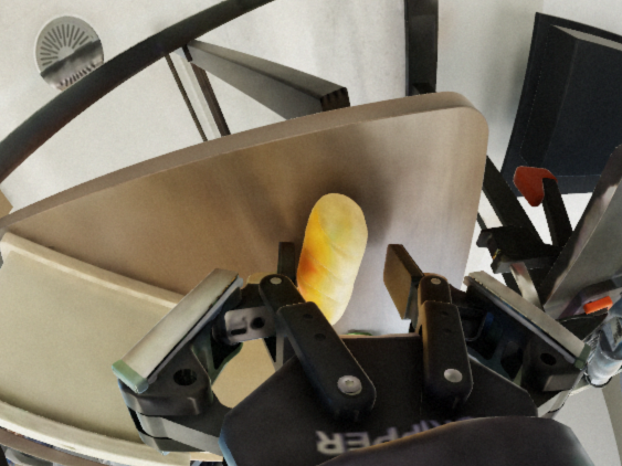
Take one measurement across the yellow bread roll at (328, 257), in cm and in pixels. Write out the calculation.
Actual span ≈ 2.8 cm
Opposite edges: (301, 249), (358, 266)
Span in the image = √((358 − 301)² + (266 − 249)²) = 59 px
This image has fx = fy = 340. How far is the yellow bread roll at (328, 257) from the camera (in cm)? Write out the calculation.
Depth = focal length × actual span / span in the image = 340 × 2.8 / 59 = 16.1 cm
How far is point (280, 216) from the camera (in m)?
0.165
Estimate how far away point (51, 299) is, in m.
0.169
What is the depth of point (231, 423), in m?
0.067
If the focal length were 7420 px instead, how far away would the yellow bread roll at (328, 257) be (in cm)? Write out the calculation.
Depth = focal length × actual span / span in the image = 7420 × 2.8 / 59 = 352.1 cm
